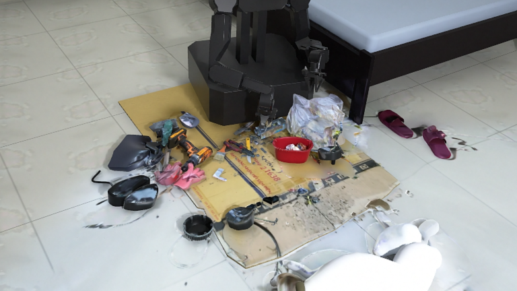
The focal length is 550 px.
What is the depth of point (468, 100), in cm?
335.9
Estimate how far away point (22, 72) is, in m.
3.37
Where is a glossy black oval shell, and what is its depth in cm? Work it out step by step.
Position in the image: (151, 192)
Endpoints: (123, 204), (158, 193)
Span in the image = √((158 - 123)² + (204 - 193)²) = 37 px
Real span ≈ 15.9 cm
Depth = focal length · real span / span in the image = 550 · 15.9 / 37 = 236.4 cm
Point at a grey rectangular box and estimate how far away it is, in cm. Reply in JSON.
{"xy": [277, 128], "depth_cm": 295.7}
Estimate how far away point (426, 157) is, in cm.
286.0
